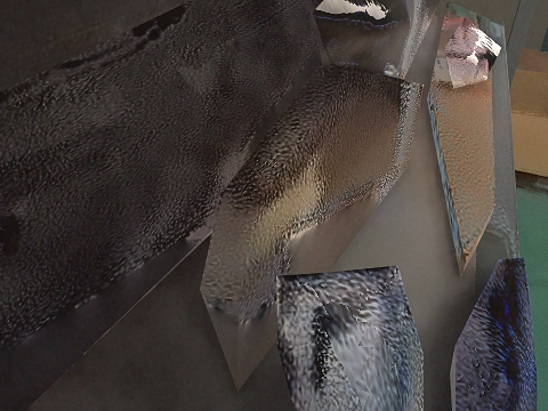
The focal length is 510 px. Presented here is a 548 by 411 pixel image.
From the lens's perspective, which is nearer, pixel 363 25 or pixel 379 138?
pixel 363 25

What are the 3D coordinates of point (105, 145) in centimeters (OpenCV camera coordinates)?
(-13.6, -4.8, 40.2)

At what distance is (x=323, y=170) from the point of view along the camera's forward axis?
1.469 ft

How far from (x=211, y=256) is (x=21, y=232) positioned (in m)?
0.135

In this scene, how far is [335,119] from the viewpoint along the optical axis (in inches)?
18.34

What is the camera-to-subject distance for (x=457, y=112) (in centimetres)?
83.9

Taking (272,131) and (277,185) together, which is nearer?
(277,185)

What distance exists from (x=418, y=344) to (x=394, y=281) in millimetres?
43

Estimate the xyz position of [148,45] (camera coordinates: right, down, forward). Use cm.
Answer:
(-10.9, -14.0, 43.7)

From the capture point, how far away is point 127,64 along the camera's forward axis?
41.6 cm

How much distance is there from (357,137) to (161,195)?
198 mm

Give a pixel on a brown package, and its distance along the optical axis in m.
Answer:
(324, 147), 0.450 m

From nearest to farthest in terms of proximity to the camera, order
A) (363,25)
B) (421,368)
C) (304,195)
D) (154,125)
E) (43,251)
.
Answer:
(421,368)
(43,251)
(304,195)
(154,125)
(363,25)

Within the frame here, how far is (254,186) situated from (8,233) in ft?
0.581

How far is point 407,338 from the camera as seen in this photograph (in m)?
0.326

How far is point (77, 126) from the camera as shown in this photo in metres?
0.378

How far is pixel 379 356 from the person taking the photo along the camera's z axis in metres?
0.282

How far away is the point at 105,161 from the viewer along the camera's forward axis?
403 millimetres
